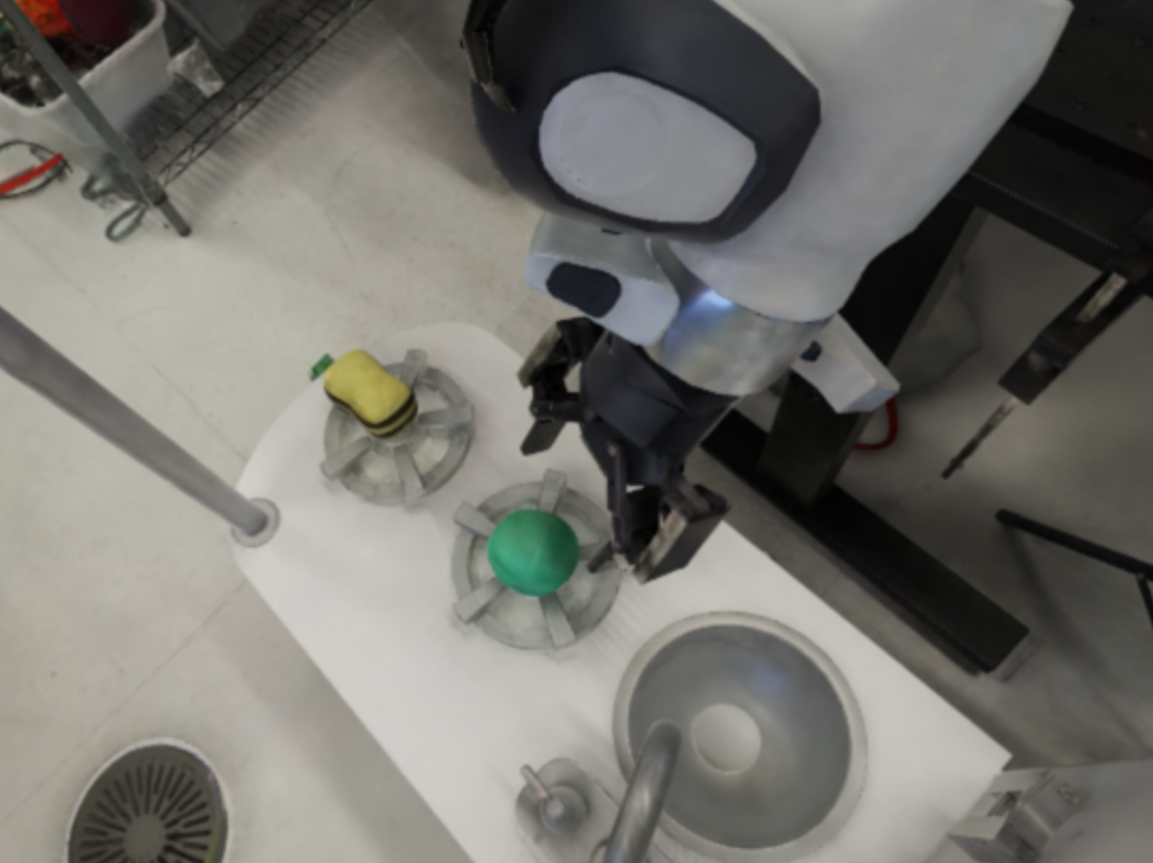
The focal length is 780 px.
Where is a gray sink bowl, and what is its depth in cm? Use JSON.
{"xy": [744, 695], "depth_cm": 59.3}
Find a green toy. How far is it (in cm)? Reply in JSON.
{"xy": [531, 567], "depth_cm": 53.1}
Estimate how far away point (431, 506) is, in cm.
64.4
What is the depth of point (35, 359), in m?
0.402
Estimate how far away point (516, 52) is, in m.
0.236
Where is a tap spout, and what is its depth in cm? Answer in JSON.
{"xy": [666, 751], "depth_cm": 39.7}
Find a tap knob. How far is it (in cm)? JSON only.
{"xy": [567, 815], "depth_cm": 47.6}
